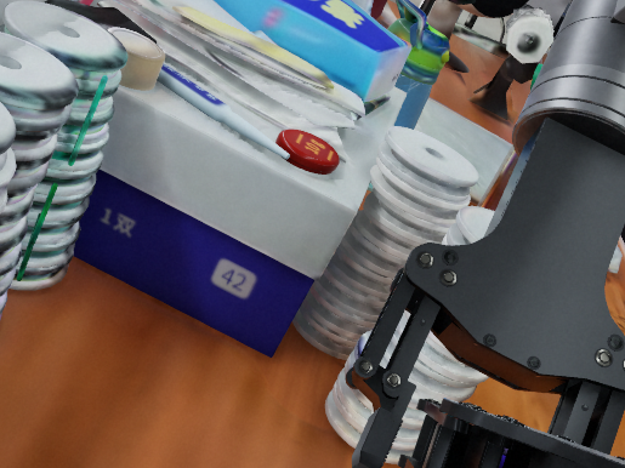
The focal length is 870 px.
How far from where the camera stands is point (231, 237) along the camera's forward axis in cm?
54.4

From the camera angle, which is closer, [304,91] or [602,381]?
[602,381]

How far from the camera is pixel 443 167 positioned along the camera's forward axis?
1.826ft

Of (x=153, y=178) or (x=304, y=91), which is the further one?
(x=304, y=91)

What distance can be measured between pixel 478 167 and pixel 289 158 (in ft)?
1.804

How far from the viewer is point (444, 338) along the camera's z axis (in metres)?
0.312

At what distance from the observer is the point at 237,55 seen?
586mm

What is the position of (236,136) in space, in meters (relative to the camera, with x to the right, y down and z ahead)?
(-0.047, -0.060, 0.534)

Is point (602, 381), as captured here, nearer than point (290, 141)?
Yes

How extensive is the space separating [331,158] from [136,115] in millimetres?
122

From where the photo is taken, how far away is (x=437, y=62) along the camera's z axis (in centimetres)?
87.2

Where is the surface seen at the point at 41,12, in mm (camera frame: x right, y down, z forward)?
(-149, -122, 480)

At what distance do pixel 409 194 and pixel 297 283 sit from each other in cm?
9.2

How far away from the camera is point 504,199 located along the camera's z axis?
0.331m

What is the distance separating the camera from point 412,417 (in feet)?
1.694

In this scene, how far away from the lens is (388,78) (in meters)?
0.708

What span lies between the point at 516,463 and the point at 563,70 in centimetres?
19.2
